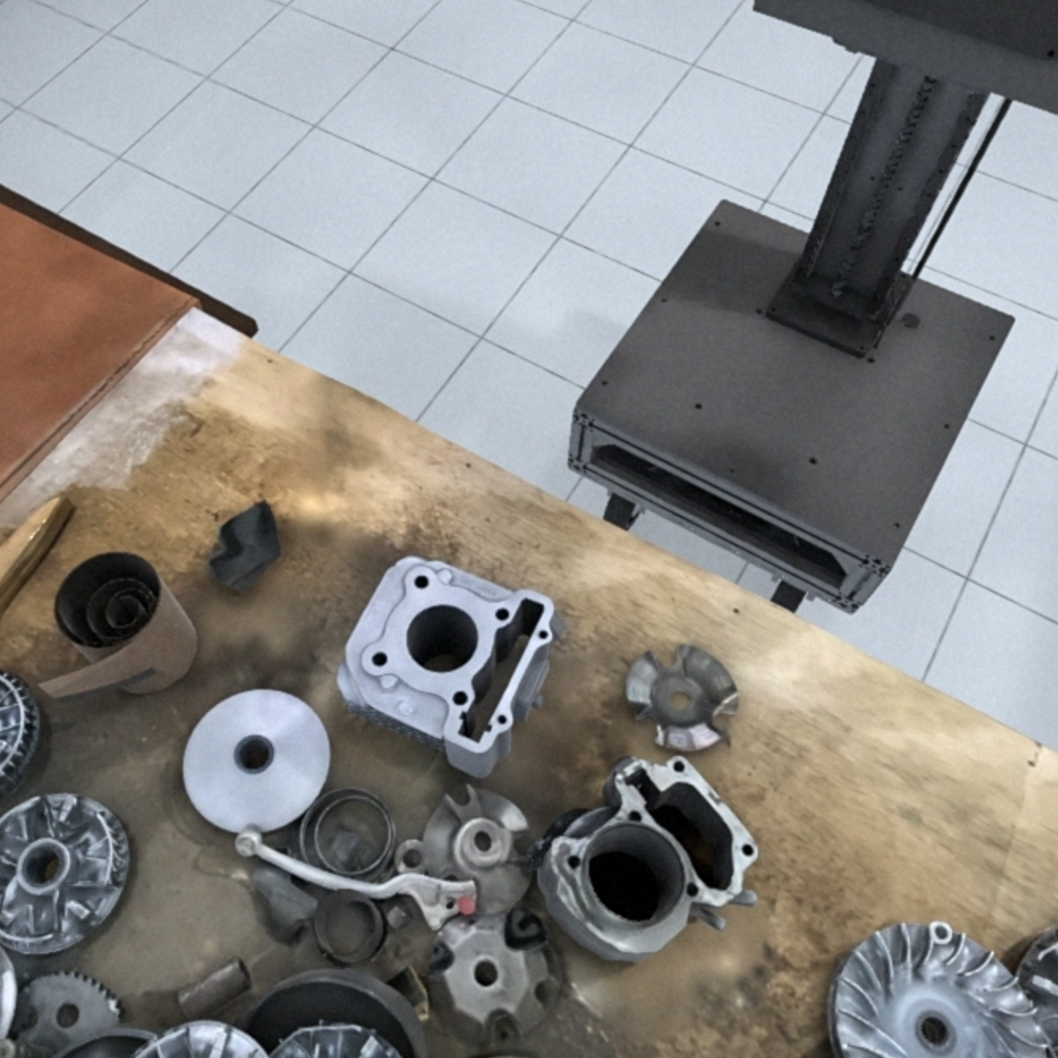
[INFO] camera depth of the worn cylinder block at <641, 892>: 69.3 cm
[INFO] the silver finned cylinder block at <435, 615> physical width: 14.3 cm
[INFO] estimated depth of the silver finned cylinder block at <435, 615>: 71.5 cm
